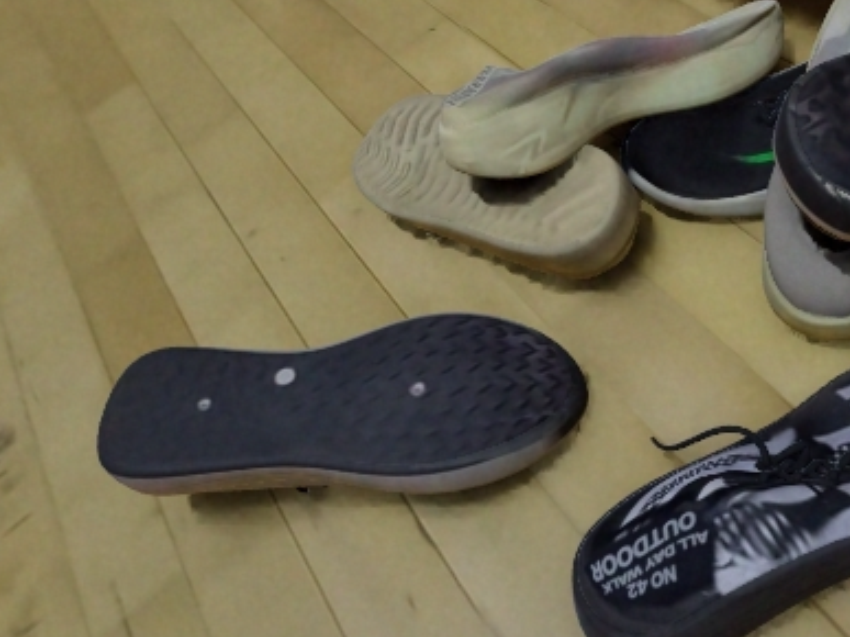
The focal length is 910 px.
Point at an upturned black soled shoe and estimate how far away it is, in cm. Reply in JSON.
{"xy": [484, 403], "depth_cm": 47.3}
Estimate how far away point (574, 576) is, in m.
0.413
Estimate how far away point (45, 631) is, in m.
0.518
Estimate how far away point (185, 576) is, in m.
0.512
